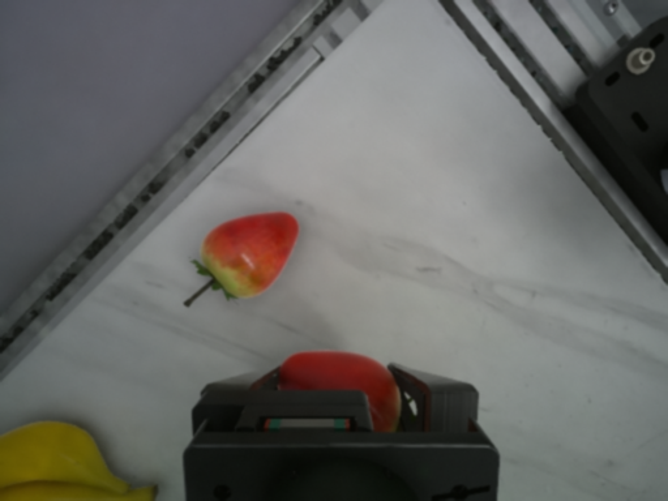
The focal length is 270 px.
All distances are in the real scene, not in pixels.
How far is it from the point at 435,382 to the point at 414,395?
0.017 metres

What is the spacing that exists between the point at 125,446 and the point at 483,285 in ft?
1.138

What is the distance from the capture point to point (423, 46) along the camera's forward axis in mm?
201

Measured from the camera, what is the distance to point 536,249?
216 millimetres

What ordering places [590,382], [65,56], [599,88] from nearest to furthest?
[65,56]
[599,88]
[590,382]

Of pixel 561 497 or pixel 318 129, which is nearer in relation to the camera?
pixel 318 129

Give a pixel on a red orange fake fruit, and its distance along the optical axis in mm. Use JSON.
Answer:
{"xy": [262, 236], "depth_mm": 170}

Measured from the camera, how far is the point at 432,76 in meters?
0.203

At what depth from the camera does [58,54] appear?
0.480 feet

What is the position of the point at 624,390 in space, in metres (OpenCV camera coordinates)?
(0.247, 0.119, 0.228)

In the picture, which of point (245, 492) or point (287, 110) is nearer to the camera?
point (245, 492)

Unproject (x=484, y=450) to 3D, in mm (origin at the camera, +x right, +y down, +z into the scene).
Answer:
(47, 63, 84)

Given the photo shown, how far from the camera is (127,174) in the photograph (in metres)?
0.257

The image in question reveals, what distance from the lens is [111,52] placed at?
0.541 feet

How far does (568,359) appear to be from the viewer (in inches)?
8.90

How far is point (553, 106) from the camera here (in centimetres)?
20.4

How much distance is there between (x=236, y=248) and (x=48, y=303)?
0.272m

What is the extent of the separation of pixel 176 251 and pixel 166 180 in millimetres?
87
